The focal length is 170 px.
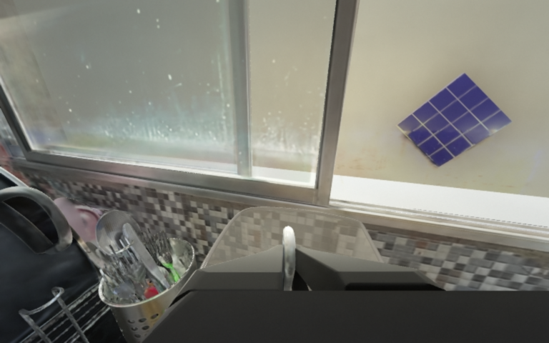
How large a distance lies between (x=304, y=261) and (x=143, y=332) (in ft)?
0.976

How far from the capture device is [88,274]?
241 millimetres

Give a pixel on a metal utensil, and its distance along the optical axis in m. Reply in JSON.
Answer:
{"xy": [126, 284], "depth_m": 0.243}

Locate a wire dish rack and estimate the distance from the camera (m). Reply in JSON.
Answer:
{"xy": [29, 339], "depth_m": 0.200}

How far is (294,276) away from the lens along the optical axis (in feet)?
0.292

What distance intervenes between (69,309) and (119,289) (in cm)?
6.7

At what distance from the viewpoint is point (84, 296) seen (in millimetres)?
245

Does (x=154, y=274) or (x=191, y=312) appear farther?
(x=154, y=274)

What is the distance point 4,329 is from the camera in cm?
18.1

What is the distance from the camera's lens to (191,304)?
0.089 feet

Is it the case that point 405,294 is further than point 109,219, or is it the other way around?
point 109,219

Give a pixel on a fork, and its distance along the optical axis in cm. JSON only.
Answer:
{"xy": [167, 256], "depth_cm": 29.1}

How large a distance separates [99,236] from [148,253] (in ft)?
0.219

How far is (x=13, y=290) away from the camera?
0.180 m

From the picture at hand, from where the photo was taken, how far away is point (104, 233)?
0.242 m

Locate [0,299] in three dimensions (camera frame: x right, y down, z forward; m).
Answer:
(-0.275, 0.129, 0.174)

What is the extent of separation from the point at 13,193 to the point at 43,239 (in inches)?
2.23

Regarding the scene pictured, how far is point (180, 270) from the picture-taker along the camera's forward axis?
1.076ft

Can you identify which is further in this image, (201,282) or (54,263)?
(54,263)

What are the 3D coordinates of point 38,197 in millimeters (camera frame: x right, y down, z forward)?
(-246, 27, 181)
